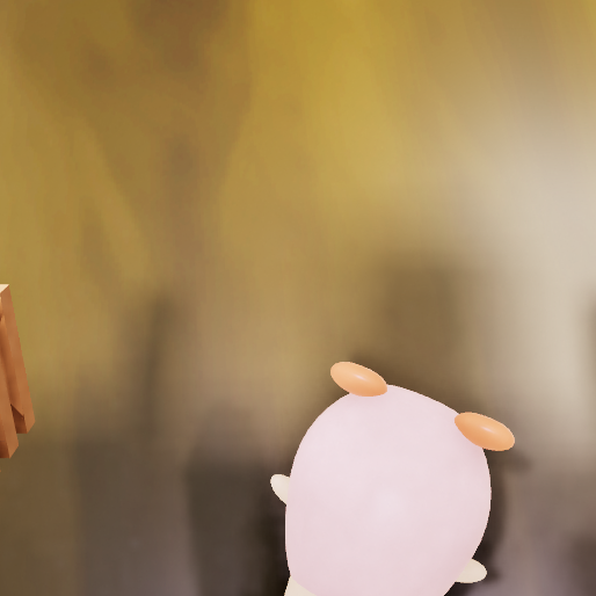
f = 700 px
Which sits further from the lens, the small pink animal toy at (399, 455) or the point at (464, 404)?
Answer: the point at (464, 404)
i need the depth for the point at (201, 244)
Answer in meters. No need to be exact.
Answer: approx. 0.13 meters
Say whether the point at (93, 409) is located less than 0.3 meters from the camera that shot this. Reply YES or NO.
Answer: YES
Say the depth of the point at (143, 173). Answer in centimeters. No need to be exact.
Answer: approx. 14 centimeters
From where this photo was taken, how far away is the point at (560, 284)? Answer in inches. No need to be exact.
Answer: approx. 5 inches
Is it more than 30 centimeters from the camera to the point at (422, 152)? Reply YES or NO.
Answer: NO
